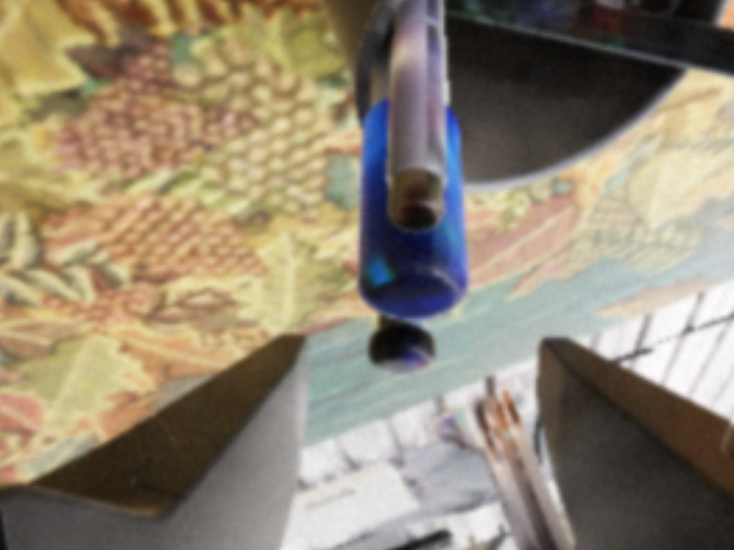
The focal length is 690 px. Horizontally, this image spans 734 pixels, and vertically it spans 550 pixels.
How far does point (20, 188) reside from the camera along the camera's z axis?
0.233 m

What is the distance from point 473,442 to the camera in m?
0.501

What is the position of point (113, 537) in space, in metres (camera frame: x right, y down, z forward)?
(-0.017, 0.017, 0.047)

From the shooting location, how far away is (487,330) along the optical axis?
0.432 meters

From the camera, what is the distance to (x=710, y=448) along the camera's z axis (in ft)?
0.224

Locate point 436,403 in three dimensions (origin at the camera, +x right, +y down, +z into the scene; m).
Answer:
(0.054, 0.095, 0.539)

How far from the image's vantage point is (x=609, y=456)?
3.18 inches

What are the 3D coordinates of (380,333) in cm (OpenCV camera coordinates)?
(0.2, 0.9, 11.6)

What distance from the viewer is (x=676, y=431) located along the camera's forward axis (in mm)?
72

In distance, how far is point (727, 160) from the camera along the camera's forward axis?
0.354 metres

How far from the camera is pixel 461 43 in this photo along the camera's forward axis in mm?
205

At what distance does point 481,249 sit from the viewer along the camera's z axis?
1.158 ft
